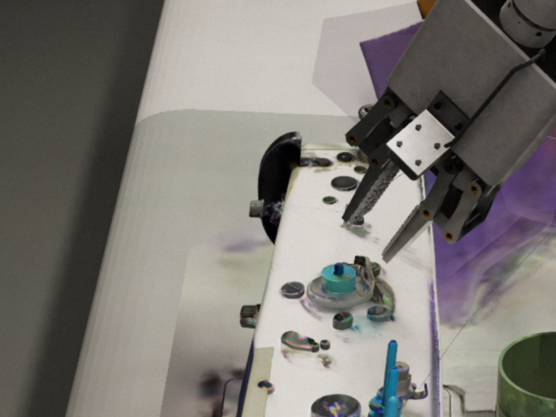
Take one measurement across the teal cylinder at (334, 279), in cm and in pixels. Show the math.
True size ~ 2.2 cm
Edges: (322, 279), (355, 279)
Size in the image = 355 - 322 = 33 px
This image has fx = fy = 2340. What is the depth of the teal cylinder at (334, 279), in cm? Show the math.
Distance = focal length * true size / size in the image = 2340 * 2.2 / 33 = 156.0 cm
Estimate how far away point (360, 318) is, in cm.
151.9
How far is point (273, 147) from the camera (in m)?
1.687
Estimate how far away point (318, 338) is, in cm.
149.7
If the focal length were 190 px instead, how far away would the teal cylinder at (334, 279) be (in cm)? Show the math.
Distance = focal length * true size / size in the image = 190 * 2.2 / 33 = 12.7 cm
